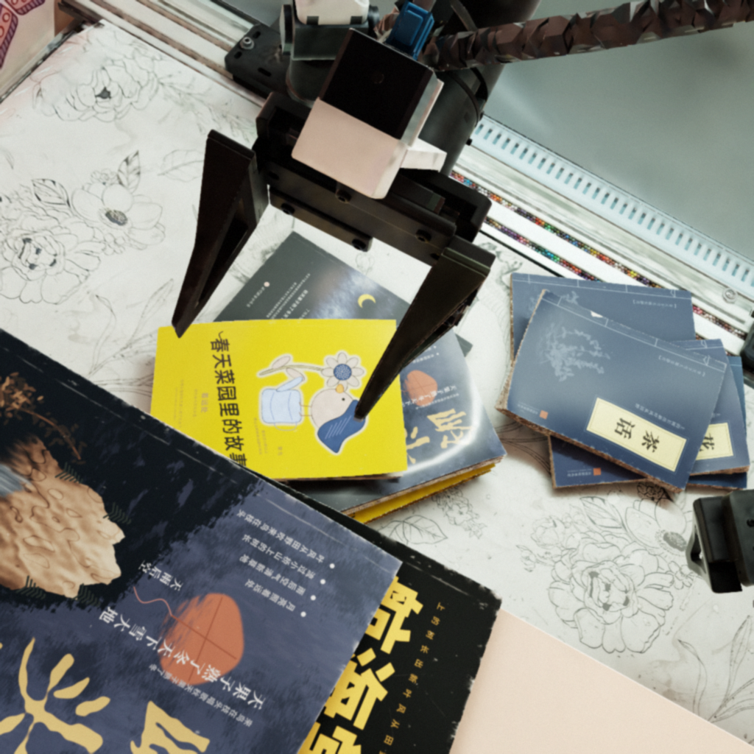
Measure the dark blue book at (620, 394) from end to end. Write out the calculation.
Physical size ≈ 18.5 cm
Endpoints: (517, 352), (706, 430)
Size in the image = √((706 - 517)² + (430 - 352)²) = 204 px
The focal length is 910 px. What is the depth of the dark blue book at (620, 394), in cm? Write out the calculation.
Depth = focal length × physical size / size in the image = 910 × 18.5 / 204 = 82.5 cm
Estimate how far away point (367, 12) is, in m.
0.809
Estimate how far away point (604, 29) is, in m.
0.259
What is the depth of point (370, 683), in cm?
33.0
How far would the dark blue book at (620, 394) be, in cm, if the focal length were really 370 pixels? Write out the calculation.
Depth = focal length × physical size / size in the image = 370 × 18.5 / 204 = 33.6 cm
